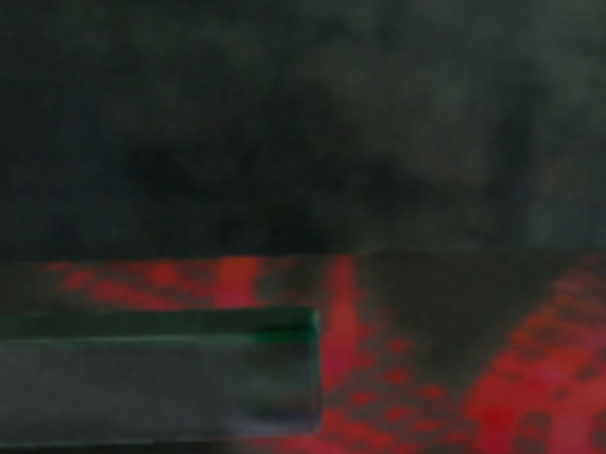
Q1. From this vantage point, how far off is the point at (476, 423) in cm? Round it. Just the number.
A1. 23

Q2. Distance of the point at (154, 373) from camera < 10 cm? (Y/N)
A2. N

Q3. Length of the straight line joining the point at (257, 370) and the point at (447, 434) in cm? Round it. Just the number.
A3. 4

Q4. Can you measure the point at (445, 368) to the point at (598, 343) in cm? Round it. Just the number.
A4. 3

Q5. the depth at the point at (257, 370) in cm? Round it. Just the number.
A5. 22

